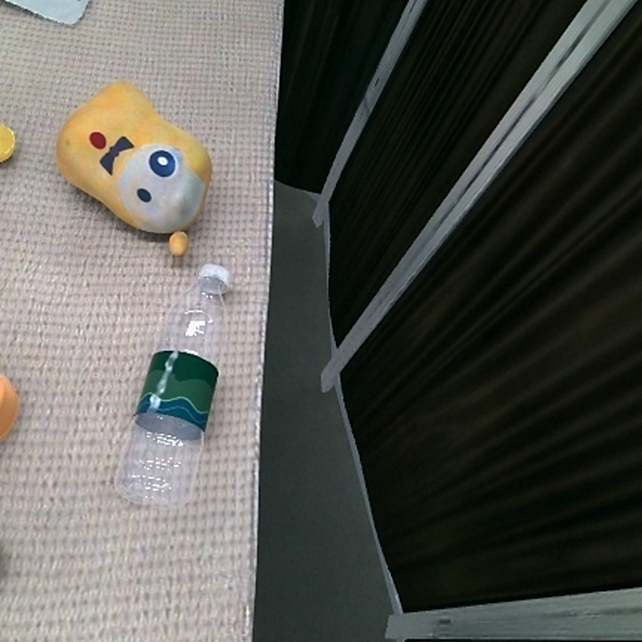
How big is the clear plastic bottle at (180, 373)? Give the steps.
True span: about 21.9 cm
Endpoints: (149, 502), (208, 263)
Apparent span = sqrt((208 - 149)^2 + (502 - 263)^2) = 246 px
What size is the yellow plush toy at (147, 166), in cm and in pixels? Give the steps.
True span: about 15.1 cm
Endpoints: (72, 112), (203, 206)
Apparent span = sqrt((203 - 72)^2 + (206 - 112)^2) = 161 px
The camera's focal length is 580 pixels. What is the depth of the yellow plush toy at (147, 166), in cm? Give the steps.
Depth = focal length * true span / apparent span = 580 * 15.1 / 161 = 54.4 cm
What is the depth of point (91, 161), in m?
0.54
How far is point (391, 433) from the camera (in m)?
1.02
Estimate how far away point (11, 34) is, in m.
0.71
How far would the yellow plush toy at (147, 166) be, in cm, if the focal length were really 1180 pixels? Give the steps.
Depth = focal length * true span / apparent span = 1180 * 15.1 / 161 = 110.7 cm
